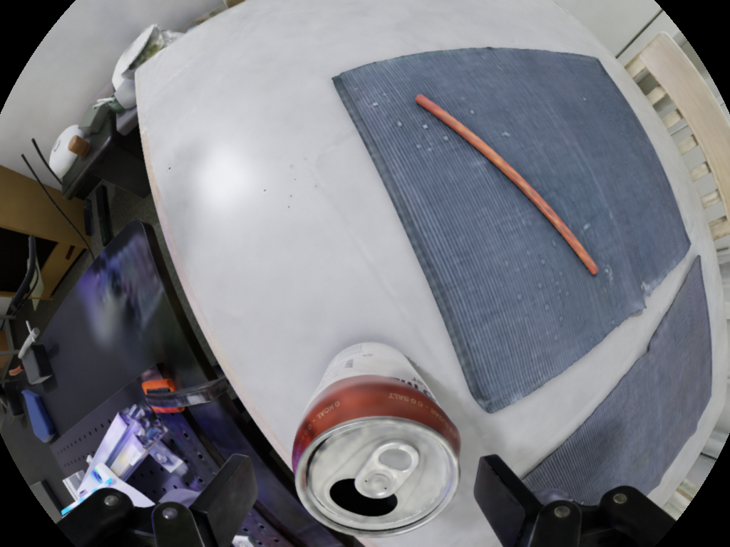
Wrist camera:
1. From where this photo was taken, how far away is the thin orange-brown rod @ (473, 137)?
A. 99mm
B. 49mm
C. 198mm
C
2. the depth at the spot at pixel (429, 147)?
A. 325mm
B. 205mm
B
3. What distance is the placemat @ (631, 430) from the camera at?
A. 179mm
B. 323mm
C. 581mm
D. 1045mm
A
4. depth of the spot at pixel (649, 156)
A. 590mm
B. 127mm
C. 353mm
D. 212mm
D
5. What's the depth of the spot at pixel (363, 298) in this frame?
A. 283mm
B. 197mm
B
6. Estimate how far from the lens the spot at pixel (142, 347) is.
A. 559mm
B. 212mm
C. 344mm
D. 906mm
B
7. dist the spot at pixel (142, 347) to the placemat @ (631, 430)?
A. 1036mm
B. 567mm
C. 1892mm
B
